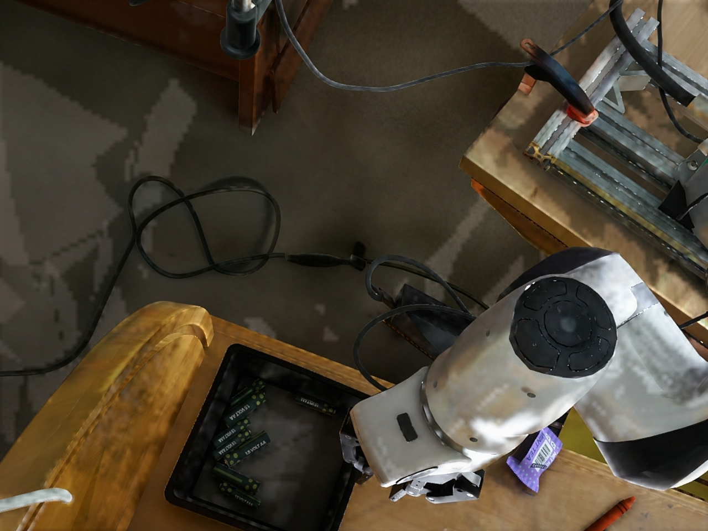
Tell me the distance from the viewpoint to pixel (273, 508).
0.89m
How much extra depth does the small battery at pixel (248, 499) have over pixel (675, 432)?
0.29m
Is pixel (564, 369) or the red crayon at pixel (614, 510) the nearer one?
Pixel (564, 369)
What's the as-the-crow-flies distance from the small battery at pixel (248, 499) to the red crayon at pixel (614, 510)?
0.39m
